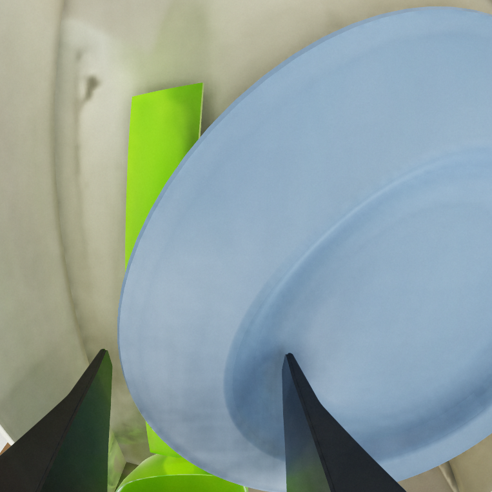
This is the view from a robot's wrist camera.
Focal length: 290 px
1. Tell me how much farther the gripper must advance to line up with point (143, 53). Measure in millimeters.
25
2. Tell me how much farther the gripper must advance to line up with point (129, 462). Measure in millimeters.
29
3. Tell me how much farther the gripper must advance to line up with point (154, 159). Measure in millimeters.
17
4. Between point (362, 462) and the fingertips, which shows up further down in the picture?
point (362, 462)
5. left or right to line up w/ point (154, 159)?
left
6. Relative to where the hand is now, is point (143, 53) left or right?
left
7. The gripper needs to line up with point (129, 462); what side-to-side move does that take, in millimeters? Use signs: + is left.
75
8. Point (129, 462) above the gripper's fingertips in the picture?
no
